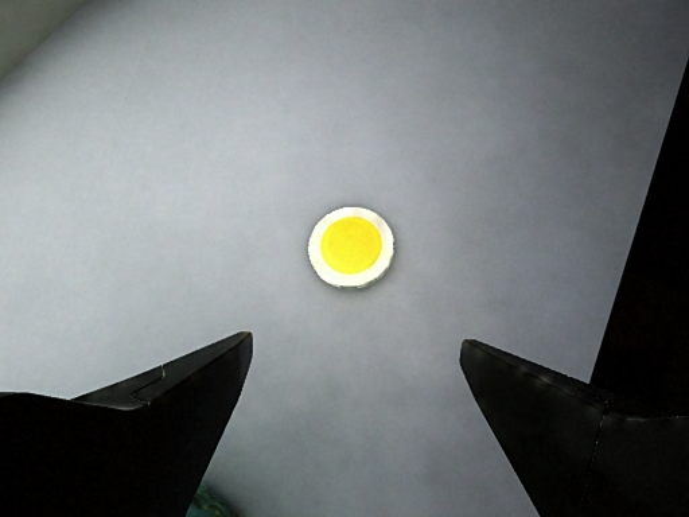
How far sideways must you move the gripper to be aligned with pixel (201, 72) in centimeters? Around 13.7 centimeters left.
What's the approach-axis offset to pixel (349, 167) from the fingertips in centimeters? About 13.2 centimeters along the axis.
Would pixel (201, 72) remain out ahead of the end effector after it moves 10 centimeters forward? yes
If I want the jaws centered on pixel (201, 72) vertically in the wrist view, how far up or down do I go in centimeters? 17.7 centimeters up relative to the gripper axis.
Please give the three-axis offset from the jaws to pixel (20, 233). In centimeters, please. Move 27.0 centimeters left, 2.7 centimeters up and 15.2 centimeters forward.
